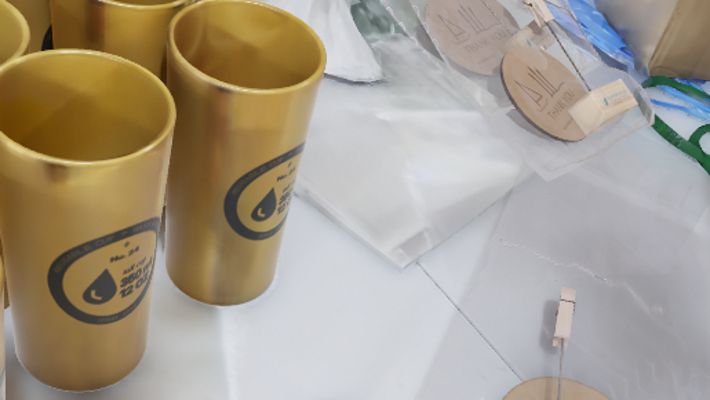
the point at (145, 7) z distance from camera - 39.6 centimeters
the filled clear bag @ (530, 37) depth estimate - 64.1 centimeters
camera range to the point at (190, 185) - 41.3 centimeters
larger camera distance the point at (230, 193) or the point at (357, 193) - The point at (357, 193)
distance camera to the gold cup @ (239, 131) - 38.4 centimeters
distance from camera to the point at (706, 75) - 74.2 centimeters
